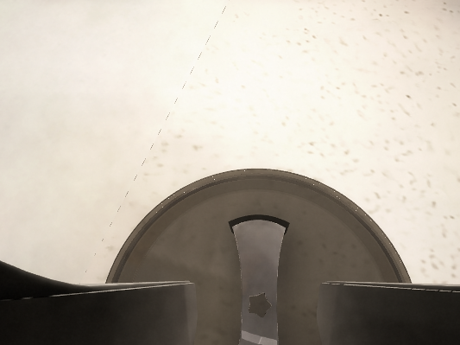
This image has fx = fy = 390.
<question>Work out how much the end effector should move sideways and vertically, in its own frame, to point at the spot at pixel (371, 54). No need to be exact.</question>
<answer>Right by 6 centimeters, up by 4 centimeters.</answer>
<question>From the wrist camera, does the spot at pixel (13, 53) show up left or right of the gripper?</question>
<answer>Left.</answer>
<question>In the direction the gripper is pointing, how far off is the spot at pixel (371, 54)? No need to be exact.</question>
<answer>13 centimeters.</answer>
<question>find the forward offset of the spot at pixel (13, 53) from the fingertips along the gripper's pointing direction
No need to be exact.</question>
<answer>13 centimeters.</answer>
